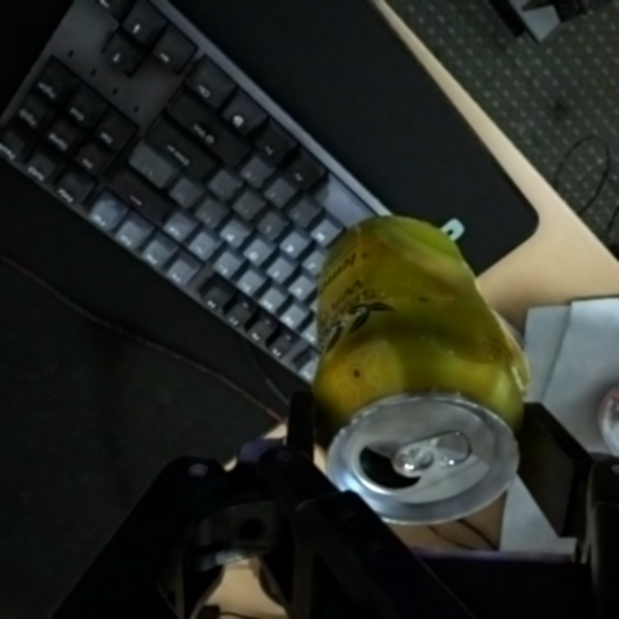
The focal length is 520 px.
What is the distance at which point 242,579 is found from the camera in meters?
0.557

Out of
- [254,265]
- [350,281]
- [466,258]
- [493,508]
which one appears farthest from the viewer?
[493,508]

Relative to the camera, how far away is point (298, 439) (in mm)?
130

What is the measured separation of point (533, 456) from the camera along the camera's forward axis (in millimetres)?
149

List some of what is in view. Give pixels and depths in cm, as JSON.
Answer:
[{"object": "yellow soda can", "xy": [387, 415], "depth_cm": 14.3}, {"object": "black cable", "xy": [242, 340], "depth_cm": 40.1}]

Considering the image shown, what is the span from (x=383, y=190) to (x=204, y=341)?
0.177m

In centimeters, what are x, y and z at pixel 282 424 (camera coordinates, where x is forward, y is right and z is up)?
(45.2, -2.3, -10.0)

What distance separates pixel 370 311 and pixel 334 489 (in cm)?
6.5

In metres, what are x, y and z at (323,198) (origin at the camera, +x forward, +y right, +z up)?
(0.322, 0.009, 0.068)

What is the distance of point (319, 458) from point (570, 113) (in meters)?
0.939

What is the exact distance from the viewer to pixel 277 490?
0.352 feet

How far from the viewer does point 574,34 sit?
983 millimetres

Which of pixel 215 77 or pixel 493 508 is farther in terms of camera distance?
pixel 493 508

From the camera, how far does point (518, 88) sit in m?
1.032

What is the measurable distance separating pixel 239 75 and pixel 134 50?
0.188 feet

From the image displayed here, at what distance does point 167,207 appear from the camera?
12.64 inches

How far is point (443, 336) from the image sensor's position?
148 mm

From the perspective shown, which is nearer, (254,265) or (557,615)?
(557,615)
